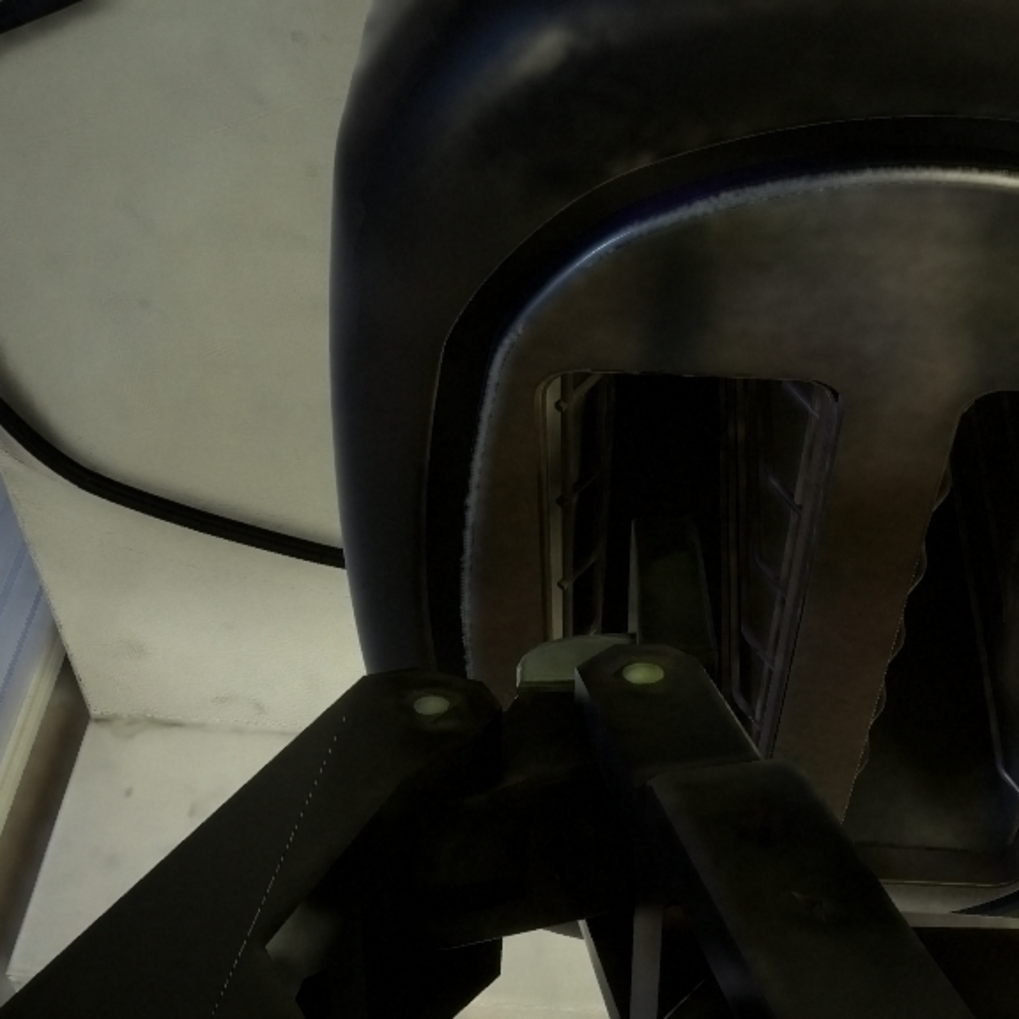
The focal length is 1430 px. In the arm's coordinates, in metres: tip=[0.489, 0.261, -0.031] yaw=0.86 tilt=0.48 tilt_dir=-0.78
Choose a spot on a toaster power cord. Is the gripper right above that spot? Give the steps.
Toaster power cord: pixel (296, 549)
Spot straight below the gripper: (839, 484)
Offset right in the picture ≈ -0.142 m
Offset up in the picture ≈ -0.255 m
Picture right, in the arm's axes = (cos(yaw), sin(yaw)) = (cos(0.86), sin(0.86)) = (0.652, 0.758)
Picture up, in the arm's axes = (-sin(yaw), cos(yaw)) = (-0.758, 0.652)
Move = offset right * picture right + offset up * picture up = -0.142 * (0.652, 0.758) + (-0.255) * (-0.758, 0.652) = (0.101, -0.274) m
New position = tip + move = (0.489, 0.261) + (0.101, -0.274) = (0.590, -0.013) m
Length of the move = sqrt(0.101^2 + (-0.274)^2) = 0.292 m
Lined up (within 0.02 m)? 0.292 >= 0.02, so no
